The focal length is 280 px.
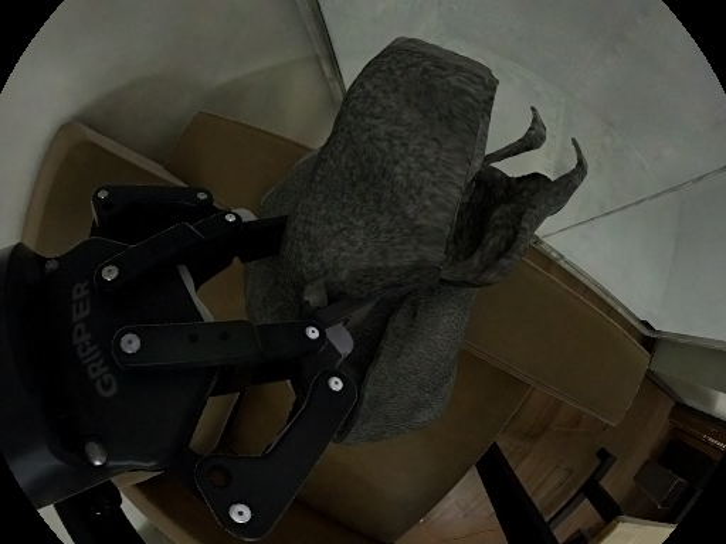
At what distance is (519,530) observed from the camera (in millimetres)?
341

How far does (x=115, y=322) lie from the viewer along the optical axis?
2.24 inches

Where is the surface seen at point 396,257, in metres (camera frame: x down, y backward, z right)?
(-0.006, -0.108, 0.013)

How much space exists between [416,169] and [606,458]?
1497 mm

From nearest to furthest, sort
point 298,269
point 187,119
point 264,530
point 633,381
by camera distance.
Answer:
point 264,530 → point 298,269 → point 633,381 → point 187,119

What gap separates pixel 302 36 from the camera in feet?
1.38

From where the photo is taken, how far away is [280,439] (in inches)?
2.39

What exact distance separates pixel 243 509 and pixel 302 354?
0.169 ft

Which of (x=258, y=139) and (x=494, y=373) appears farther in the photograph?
(x=494, y=373)

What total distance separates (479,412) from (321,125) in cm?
80.9

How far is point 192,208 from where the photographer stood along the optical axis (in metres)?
0.10

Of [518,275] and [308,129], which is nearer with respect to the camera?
[518,275]

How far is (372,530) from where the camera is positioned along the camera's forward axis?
46.6 centimetres

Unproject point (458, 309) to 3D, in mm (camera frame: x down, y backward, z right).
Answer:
(23, -165, 59)

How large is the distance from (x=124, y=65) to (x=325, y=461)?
0.76 meters

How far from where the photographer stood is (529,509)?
0.38 m

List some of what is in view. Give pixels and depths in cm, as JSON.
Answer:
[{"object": "grey towel", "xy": [394, 156], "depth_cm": 9.4}]

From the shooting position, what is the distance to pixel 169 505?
0.30 m
